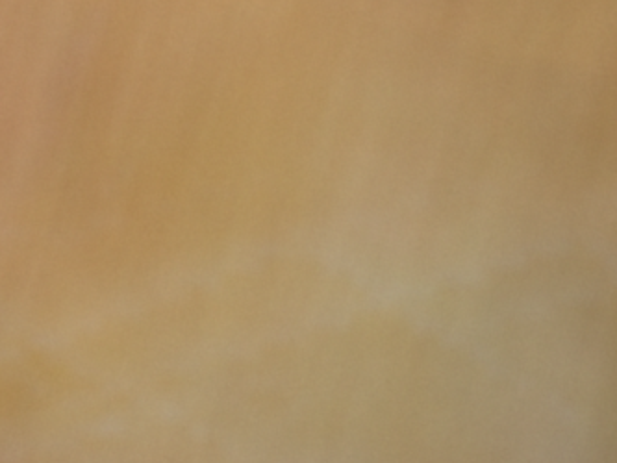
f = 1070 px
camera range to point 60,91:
359 millimetres
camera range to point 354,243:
308 millimetres
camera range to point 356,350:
306 millimetres
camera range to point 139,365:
340 millimetres
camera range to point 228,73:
329 millimetres
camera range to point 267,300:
320 millimetres
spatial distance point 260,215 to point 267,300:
26 millimetres
